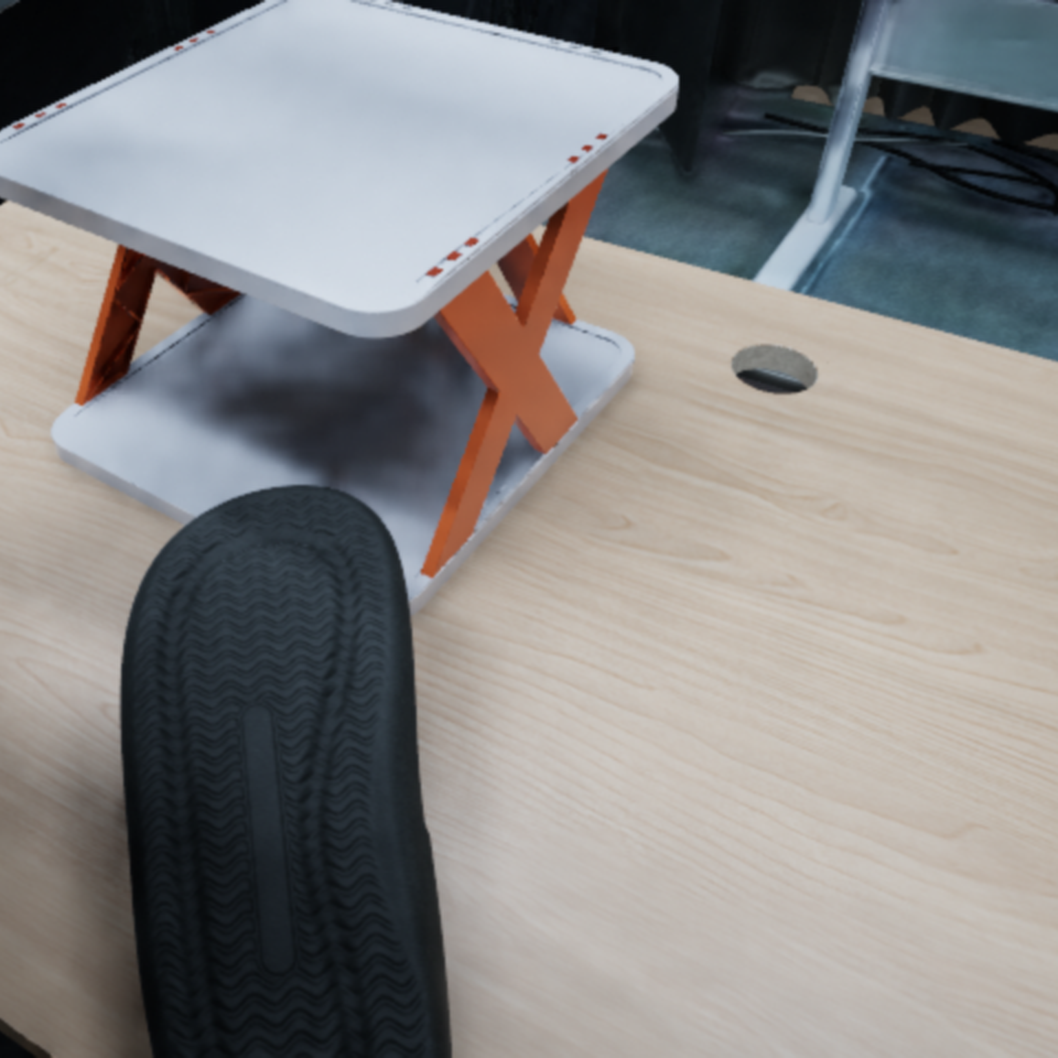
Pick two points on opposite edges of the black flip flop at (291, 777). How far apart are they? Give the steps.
Actual size ≈ 10.6 cm
Opposite edges: (123, 793), (418, 766)
Size in the image = √((418 − 123)² + (793 − 766)²) = 296 px
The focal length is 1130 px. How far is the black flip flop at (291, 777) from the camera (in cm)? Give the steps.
Distance = focal length × actual size / size in the image = 1130 × 10.6 / 296 = 40.5 cm
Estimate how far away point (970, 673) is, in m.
0.51
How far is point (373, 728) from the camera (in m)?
0.42
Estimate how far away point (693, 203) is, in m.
2.01
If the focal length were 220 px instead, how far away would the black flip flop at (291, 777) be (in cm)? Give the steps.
Distance = focal length × actual size / size in the image = 220 × 10.6 / 296 = 7.9 cm
